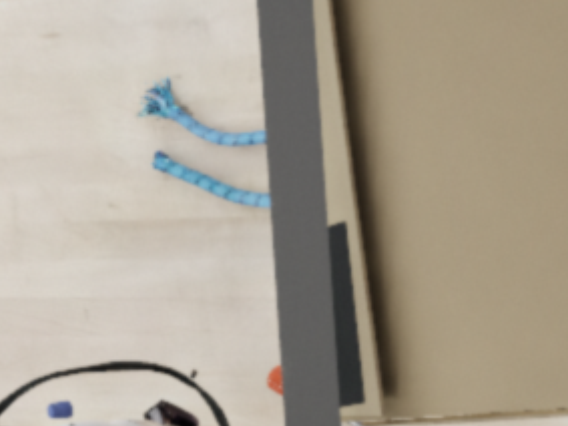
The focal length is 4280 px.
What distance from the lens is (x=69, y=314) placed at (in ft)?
15.711

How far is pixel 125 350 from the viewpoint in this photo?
15.447 ft

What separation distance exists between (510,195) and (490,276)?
2.99 inches

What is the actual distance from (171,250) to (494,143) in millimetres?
973

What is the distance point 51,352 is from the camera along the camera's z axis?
15.820 ft

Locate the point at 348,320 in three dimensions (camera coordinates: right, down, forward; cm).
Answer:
(5.8, 9.6, 384.1)

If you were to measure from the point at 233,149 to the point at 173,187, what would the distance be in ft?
0.387

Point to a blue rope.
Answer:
(215,185)

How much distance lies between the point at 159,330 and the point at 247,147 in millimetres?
264

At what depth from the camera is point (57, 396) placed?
481.9 cm

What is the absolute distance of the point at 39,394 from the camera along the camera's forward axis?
4847mm

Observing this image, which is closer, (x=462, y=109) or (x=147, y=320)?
(x=462, y=109)

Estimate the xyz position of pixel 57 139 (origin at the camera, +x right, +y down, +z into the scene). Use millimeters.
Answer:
(-254, -82, 4783)

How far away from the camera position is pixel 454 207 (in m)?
3.752

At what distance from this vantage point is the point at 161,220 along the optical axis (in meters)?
4.638

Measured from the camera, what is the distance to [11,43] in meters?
4.842
